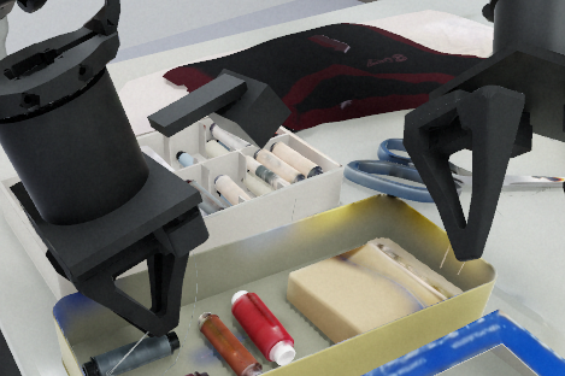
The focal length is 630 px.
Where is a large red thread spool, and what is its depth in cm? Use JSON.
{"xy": [263, 324], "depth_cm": 39.6}
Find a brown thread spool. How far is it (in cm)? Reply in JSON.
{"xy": [248, 370], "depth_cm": 37.8}
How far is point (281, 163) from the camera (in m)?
0.524
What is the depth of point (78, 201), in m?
0.280
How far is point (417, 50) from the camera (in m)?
0.762
